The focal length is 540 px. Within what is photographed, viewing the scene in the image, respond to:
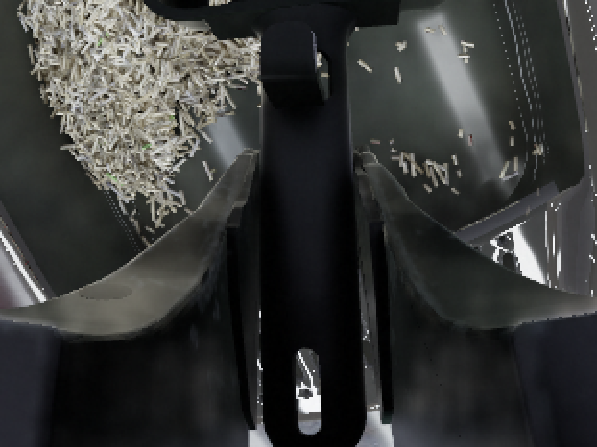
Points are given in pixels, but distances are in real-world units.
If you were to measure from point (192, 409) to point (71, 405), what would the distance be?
0.036 m

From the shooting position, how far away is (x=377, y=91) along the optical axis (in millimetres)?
233

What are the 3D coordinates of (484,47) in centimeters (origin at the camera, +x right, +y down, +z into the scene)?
(8.2, -7.6, 21.6)

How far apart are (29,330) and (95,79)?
9.41 inches

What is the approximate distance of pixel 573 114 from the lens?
20.4 cm

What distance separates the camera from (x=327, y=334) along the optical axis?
115 mm

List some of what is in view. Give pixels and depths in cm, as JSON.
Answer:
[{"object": "black litter scoop", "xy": [306, 246], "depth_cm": 12.0}]

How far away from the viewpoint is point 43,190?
246 millimetres

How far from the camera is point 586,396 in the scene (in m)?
0.029

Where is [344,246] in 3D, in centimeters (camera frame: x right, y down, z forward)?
(1.0, 0.5, 12.0)

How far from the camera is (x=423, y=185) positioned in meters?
0.249

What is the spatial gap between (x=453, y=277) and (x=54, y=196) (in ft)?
0.758

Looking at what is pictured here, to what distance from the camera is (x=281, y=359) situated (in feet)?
0.378

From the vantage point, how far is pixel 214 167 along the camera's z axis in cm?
26.3
